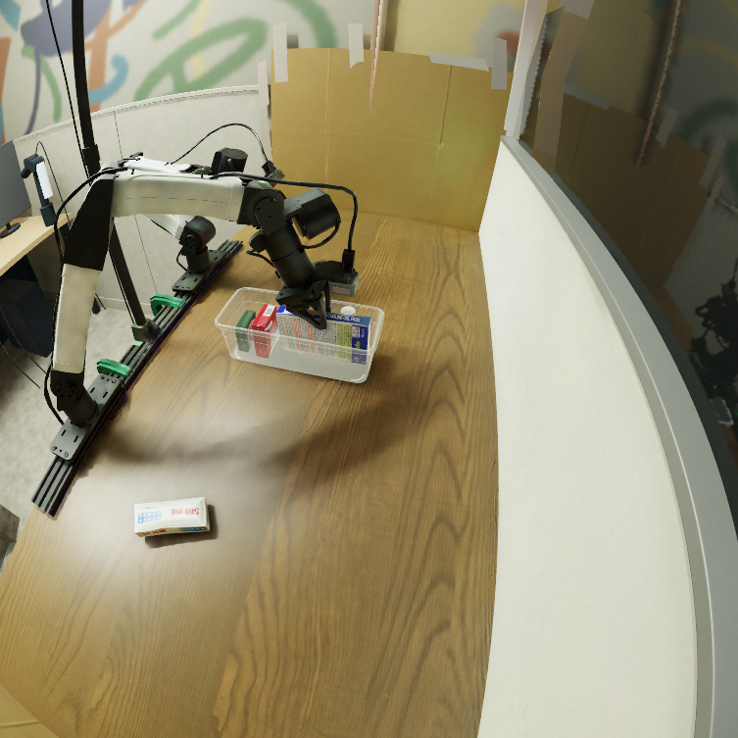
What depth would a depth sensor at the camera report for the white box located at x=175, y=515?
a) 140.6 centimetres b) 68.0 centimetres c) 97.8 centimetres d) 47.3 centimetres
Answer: d
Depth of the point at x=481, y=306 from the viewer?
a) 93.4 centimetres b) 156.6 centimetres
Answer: a
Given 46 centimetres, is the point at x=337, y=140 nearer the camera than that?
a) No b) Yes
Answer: a
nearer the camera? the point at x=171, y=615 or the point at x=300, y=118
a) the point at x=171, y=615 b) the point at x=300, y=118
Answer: a
